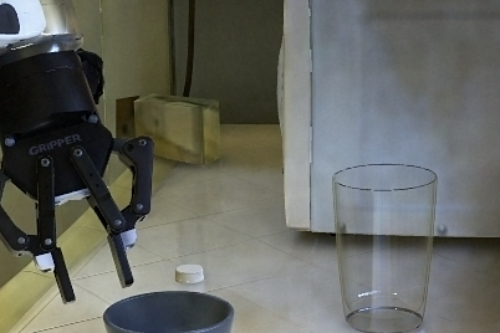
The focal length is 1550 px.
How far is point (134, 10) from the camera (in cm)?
207.0
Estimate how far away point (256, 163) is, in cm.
187.6
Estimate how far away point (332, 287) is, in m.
1.429
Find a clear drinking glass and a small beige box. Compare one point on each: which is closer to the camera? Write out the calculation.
Clear drinking glass: at (376, 228), depth ≈ 126.9 cm
Small beige box: at (192, 121), depth ≈ 186.8 cm
Comparison: 126.9 < 186.8
Closer to the camera: clear drinking glass
